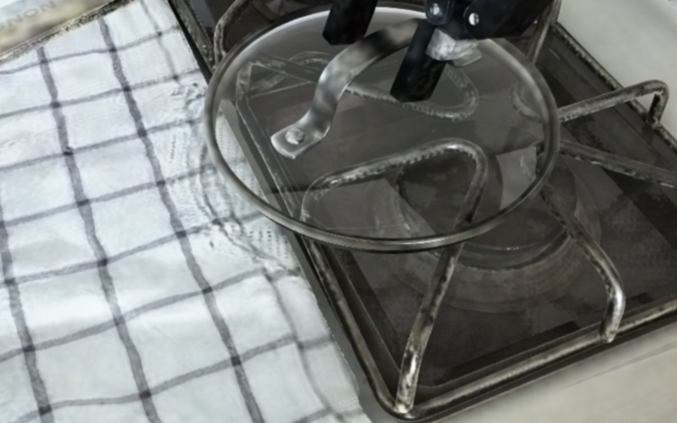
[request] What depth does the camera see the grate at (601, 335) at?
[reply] 35.5 cm.
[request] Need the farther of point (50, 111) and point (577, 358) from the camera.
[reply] Point (50, 111).
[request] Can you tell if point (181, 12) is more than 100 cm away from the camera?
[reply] No.
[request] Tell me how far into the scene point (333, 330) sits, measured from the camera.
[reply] 36.1 cm.
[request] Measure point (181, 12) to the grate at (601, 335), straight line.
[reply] 30.9 cm.
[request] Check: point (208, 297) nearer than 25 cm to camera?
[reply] No.
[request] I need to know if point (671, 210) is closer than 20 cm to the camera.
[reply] No.
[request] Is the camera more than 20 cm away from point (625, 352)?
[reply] Yes.
